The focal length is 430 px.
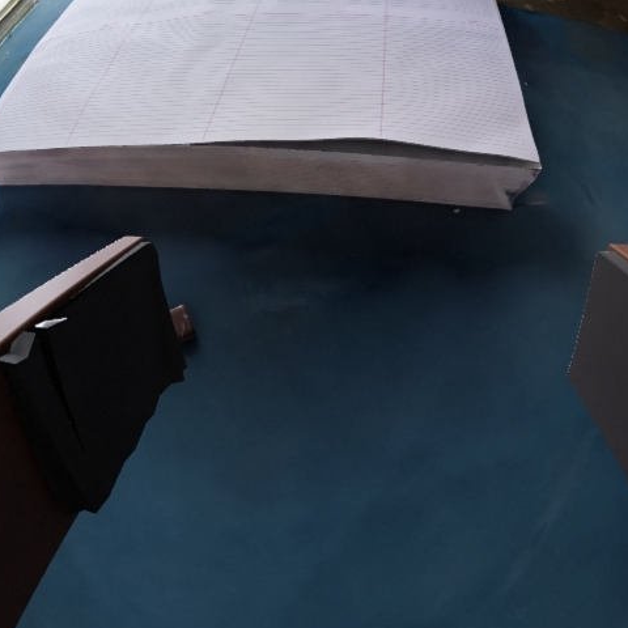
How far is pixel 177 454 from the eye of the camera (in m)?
0.446

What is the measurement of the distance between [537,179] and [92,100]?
65.1cm

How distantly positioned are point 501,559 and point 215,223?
1.713 feet

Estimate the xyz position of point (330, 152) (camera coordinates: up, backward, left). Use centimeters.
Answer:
(17.9, -45.0, -1.6)

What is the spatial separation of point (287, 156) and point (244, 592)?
0.488m

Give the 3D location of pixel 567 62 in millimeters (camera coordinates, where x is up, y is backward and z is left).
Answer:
(454, -588, -464)

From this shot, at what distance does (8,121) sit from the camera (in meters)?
0.520

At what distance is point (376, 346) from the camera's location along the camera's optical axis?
0.466 metres

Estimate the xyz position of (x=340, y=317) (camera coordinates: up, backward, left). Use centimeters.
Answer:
(-0.4, -48.0, -3.0)

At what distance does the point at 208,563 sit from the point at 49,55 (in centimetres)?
80.8

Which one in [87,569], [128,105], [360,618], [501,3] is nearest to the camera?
[360,618]

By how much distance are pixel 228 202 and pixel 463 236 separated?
30.7 centimetres

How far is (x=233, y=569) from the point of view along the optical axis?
401 millimetres

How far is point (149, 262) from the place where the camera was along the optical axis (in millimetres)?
66

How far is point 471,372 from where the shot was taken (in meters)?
0.445

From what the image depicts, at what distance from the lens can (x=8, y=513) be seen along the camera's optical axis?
0.118 ft

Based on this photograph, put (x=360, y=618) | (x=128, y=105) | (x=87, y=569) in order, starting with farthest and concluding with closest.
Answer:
(x=128, y=105)
(x=87, y=569)
(x=360, y=618)

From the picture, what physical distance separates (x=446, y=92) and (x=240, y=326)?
37.9 centimetres

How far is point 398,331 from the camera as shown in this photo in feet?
1.536

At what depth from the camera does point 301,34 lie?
517 mm

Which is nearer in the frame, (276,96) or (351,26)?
(276,96)

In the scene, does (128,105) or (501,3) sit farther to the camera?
(501,3)

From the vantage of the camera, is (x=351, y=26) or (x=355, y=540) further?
(x=351, y=26)
